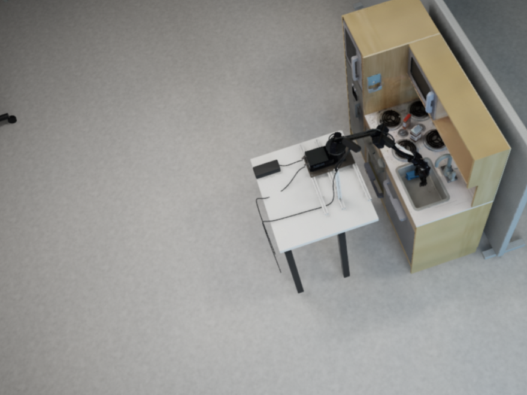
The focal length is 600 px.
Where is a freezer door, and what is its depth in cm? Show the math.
Location: (357, 67)
Edges: (343, 21), (362, 84)
Span in pixels = √((362 − 343)² + (84 − 21)²) = 66 px
True span ≈ 32.1 cm
Depth = focal length × true span ÷ span in pixels = 600 × 32.1 ÷ 66 = 291.8 cm
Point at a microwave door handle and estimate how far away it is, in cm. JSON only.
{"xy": [430, 100], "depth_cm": 272.0}
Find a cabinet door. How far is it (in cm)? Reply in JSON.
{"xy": [405, 227], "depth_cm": 308.2}
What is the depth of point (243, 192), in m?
3.720
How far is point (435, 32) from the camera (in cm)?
282.8
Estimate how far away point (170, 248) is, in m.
3.575
